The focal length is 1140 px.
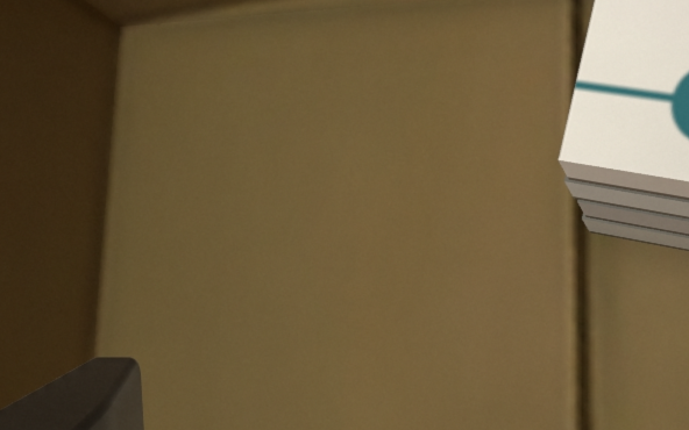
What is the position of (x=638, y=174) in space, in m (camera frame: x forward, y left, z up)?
(0.255, -0.066, 0.009)

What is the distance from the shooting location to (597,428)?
1.032 ft

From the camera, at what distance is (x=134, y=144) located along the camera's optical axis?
15.10 inches

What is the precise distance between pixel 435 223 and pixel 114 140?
0.387 feet

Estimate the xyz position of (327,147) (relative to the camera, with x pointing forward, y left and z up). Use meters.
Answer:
(0.360, 0.005, 0.022)

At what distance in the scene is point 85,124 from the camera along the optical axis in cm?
37.3

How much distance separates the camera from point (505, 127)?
1.125ft

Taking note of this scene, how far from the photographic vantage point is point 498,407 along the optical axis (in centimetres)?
32.4

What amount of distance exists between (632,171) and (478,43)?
109mm

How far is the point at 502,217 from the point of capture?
33.7 cm

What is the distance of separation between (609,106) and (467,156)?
0.290ft

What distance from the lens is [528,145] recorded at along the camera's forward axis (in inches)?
13.35

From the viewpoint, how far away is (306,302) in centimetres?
35.0

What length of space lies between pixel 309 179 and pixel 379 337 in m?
0.056

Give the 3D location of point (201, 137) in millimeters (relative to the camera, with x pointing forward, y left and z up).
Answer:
(376, 47, 26)

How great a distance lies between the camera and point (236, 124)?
1.223ft

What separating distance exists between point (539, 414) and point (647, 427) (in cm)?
2.9
